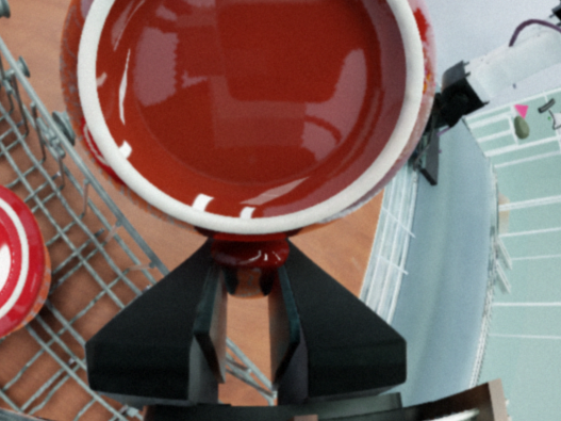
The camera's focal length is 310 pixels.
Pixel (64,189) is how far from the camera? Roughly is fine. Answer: 0.21 metres.
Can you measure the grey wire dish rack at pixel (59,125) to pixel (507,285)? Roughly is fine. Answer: 1.22 metres.
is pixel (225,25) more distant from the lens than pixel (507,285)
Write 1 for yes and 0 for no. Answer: 0
